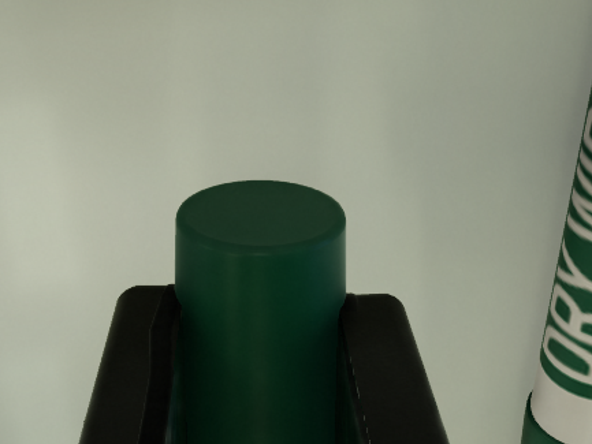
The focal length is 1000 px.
Query: Camera-to-point x=326, y=198 range? Round it. Say it as you would aloud.
Result: ten centimetres
Query: Camera-to-point x=259, y=152 range? Round it. Say it as you would aloud.
Result: fourteen centimetres
Query: Camera-to-point x=327, y=276 range? Round it. Say it as you would aloud.
Result: nine centimetres
Query: Camera-to-point x=148, y=334 range? Round it. Say it as you would aloud.
Result: nine centimetres
